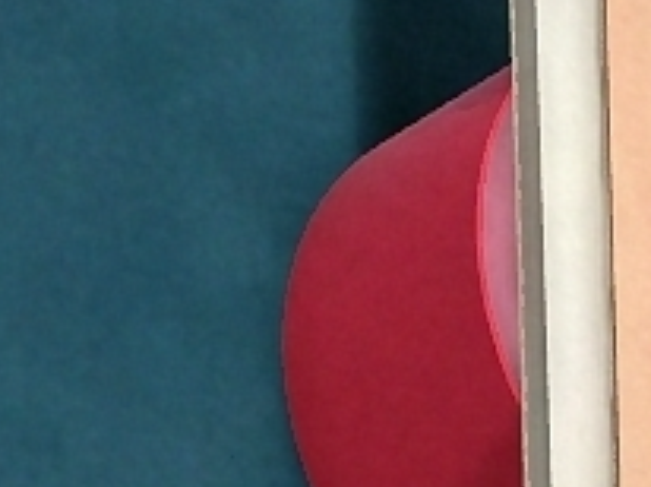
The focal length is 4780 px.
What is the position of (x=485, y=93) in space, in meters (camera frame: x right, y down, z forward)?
(0.023, -0.021, 0.677)

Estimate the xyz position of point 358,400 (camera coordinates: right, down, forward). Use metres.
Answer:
(0.005, 0.022, 0.672)

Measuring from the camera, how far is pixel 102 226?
0.678 meters

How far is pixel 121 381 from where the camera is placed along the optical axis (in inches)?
26.39

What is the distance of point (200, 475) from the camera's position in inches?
26.48

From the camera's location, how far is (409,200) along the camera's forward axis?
0.673 m

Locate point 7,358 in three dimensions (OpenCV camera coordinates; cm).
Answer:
(-4.4, 1.6, 66.0)

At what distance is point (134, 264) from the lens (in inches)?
26.73

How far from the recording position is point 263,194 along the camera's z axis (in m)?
0.698

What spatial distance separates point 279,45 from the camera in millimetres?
710

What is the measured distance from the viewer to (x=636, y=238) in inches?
25.91

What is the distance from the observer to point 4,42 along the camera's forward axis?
679 mm
